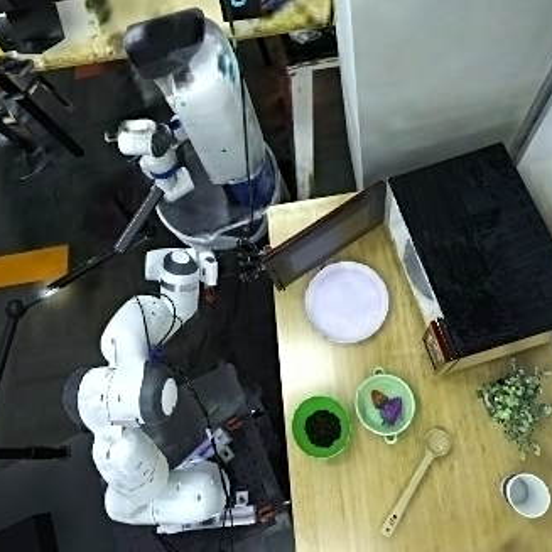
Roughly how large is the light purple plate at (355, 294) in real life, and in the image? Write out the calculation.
Real span ≈ 24.6 cm
Opposite edges: (317, 330), (376, 272)
Span in the image = √((376 − 317)² + (330 − 272)²) = 83 px
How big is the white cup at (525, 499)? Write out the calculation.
Real span ≈ 10.3 cm
Opposite edges: (525, 474), (525, 516)
Span in the image = 516 − 474 = 42 px
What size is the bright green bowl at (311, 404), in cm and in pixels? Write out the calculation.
Real span ≈ 15.9 cm
Opposite edges: (292, 427), (351, 427)
Span in the image = 351 − 292 = 59 px
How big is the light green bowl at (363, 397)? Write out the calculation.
Real span ≈ 15.9 cm
Opposite edges: (359, 386), (410, 422)
Span in the image = √((410 − 359)² + (422 − 386)²) = 62 px
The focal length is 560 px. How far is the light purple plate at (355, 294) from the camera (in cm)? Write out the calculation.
Depth = focal length × real span ÷ span in the image = 560 × 24.6 ÷ 83 = 166.0 cm
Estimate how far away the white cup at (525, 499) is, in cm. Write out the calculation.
Depth = focal length × real span ÷ span in the image = 560 × 10.3 ÷ 42 = 137.3 cm
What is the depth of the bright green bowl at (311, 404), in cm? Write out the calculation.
Depth = focal length × real span ÷ span in the image = 560 × 15.9 ÷ 59 = 150.9 cm
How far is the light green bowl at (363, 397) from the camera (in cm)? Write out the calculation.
Depth = focal length × real span ÷ span in the image = 560 × 15.9 ÷ 62 = 143.6 cm
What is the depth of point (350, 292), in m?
1.659
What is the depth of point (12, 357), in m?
2.707
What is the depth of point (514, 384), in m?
1.320
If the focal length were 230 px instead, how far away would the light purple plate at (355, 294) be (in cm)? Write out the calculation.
Depth = focal length × real span ÷ span in the image = 230 × 24.6 ÷ 83 = 68.2 cm
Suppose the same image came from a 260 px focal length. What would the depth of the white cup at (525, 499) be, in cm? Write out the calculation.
Depth = focal length × real span ÷ span in the image = 260 × 10.3 ÷ 42 = 63.8 cm
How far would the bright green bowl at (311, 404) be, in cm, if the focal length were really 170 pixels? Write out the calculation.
Depth = focal length × real span ÷ span in the image = 170 × 15.9 ÷ 59 = 45.8 cm
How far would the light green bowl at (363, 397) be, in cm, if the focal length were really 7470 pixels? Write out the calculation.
Depth = focal length × real span ÷ span in the image = 7470 × 15.9 ÷ 62 = 1915.7 cm
